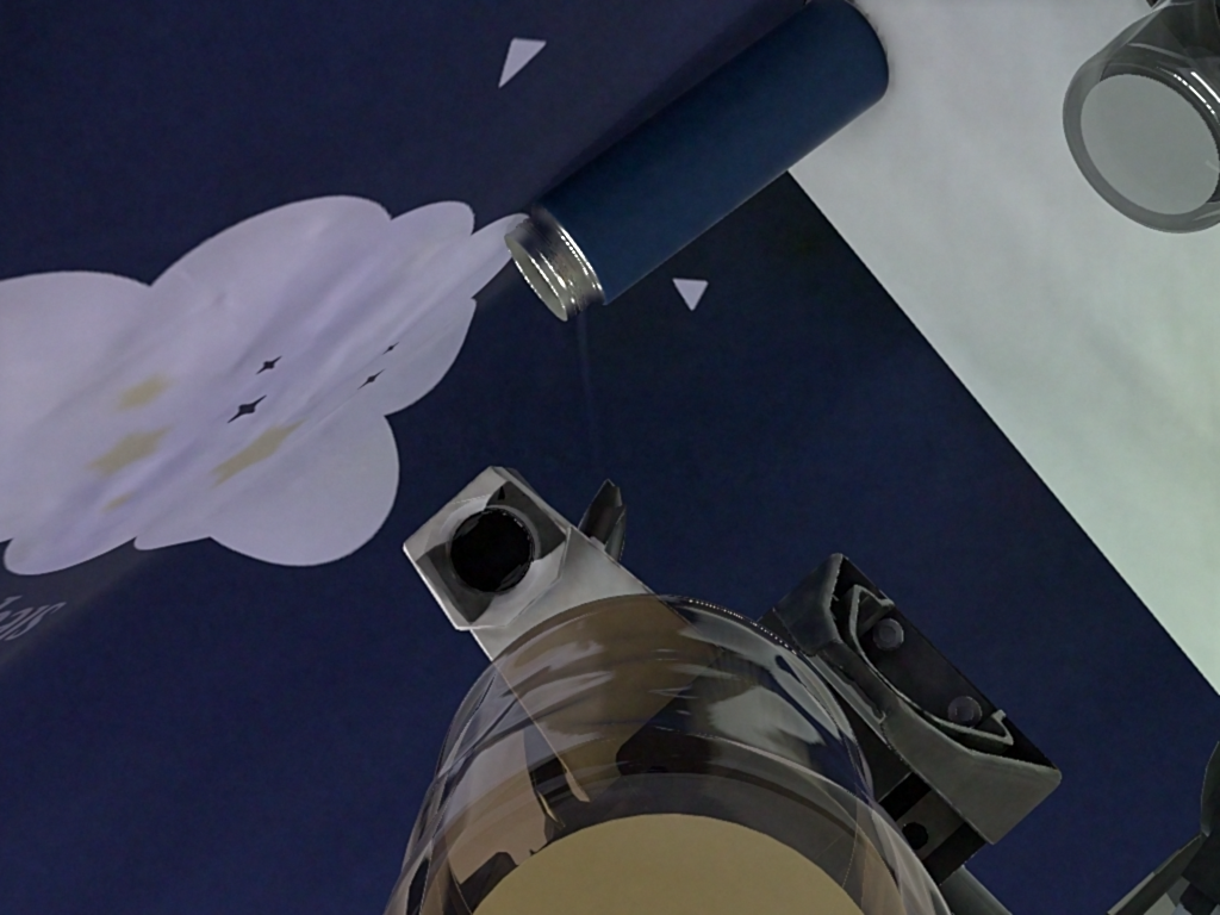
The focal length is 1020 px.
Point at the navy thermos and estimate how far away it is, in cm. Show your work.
Location: (686, 148)
Edges: (529, 283), (873, 27)
Apparent span = √((873 − 529)² + (283 − 27)²) = 429 px
Physical span ≈ 21.9 cm
Distance = focal length × physical span ÷ apparent span = 1020 × 21.9 ÷ 429 = 52.1 cm
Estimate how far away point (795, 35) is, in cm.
51.7
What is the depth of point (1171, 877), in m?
1.635
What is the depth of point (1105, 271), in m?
0.490
